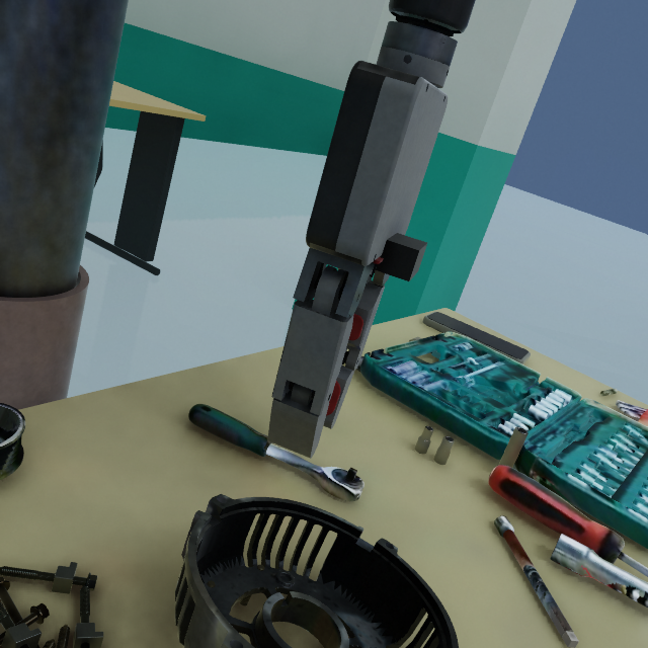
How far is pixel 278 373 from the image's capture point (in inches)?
17.76

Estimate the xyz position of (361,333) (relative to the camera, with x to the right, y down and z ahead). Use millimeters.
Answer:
(30, 7, 521)

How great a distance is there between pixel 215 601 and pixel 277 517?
0.209ft

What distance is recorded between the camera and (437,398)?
0.70 meters

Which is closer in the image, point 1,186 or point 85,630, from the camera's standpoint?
point 85,630

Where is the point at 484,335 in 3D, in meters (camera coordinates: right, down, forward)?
(0.241, 0.018, 1.007)

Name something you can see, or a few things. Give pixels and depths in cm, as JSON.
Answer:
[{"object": "green handled ratchet", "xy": [239, 432], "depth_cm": 53.5}]

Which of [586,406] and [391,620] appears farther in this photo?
[586,406]

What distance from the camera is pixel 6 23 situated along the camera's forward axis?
44.0cm

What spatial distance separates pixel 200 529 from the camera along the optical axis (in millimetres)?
331

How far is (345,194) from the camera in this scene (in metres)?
0.39

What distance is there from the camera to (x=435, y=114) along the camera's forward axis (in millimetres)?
461

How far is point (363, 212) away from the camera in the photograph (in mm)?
392

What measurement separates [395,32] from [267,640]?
1.152ft

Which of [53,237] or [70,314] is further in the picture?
[70,314]

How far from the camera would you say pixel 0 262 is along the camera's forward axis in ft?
1.65

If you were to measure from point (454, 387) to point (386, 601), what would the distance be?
15.50 inches

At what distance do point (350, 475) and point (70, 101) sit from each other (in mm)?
345
